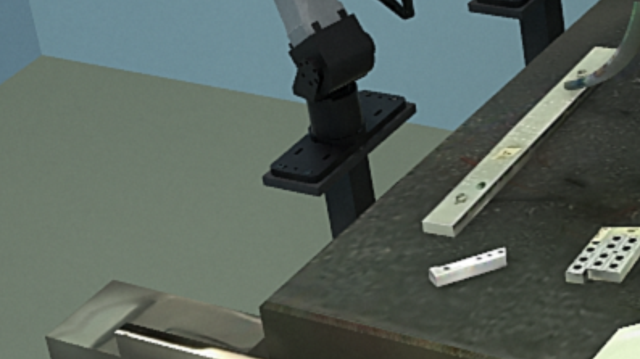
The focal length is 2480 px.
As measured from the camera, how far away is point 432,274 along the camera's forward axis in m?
2.639

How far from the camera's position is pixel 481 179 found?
279.6 cm

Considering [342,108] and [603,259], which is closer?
[603,259]

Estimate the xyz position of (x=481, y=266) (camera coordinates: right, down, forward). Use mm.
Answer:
(172, 93, 2645)

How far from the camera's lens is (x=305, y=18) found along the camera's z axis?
2.828m

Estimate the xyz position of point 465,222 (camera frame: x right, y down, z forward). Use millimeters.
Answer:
(160, 48, 2739)

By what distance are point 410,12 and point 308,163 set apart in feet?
0.921

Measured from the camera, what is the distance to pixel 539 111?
114.60 inches

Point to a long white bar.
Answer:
(463, 213)

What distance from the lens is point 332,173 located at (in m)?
2.862

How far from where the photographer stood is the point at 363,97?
299.2 centimetres

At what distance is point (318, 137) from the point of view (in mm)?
2905

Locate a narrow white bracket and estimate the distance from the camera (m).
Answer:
[486,261], 2.644 m

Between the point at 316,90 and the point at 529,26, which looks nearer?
the point at 316,90

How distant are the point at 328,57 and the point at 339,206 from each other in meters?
0.220

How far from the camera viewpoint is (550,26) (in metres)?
3.254

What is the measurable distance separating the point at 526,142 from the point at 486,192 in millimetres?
113

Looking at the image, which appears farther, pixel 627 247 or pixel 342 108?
pixel 342 108

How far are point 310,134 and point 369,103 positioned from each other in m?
0.102
